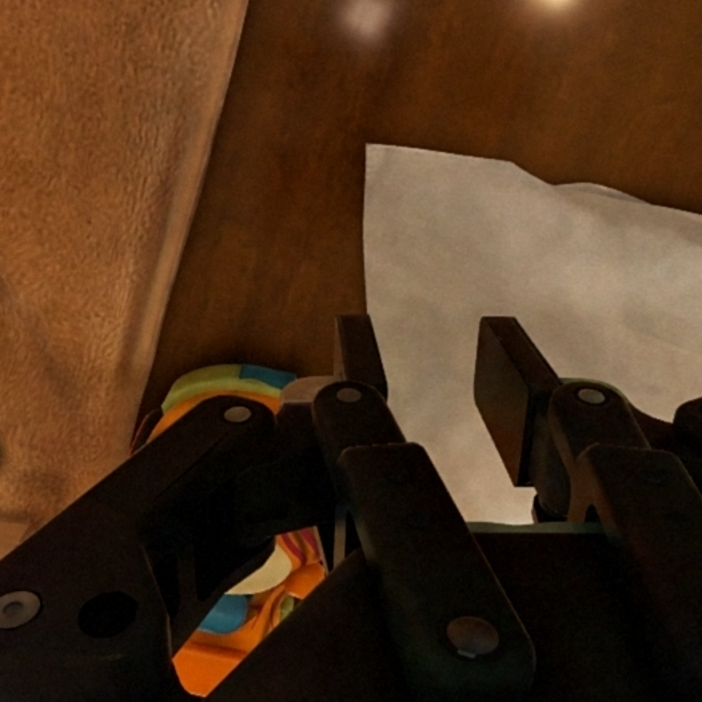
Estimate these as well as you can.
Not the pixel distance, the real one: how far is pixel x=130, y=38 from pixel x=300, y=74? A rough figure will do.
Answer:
approximately 6 centimeters
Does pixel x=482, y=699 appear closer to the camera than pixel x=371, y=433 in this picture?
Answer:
yes
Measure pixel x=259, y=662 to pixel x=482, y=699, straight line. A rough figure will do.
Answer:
approximately 2 centimeters
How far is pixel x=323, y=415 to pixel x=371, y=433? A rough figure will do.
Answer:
approximately 1 centimeter
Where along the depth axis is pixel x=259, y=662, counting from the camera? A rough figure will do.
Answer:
approximately 8 centimeters
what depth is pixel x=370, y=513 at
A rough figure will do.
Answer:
approximately 9 centimeters
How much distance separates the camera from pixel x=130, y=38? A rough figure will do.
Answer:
approximately 25 centimeters
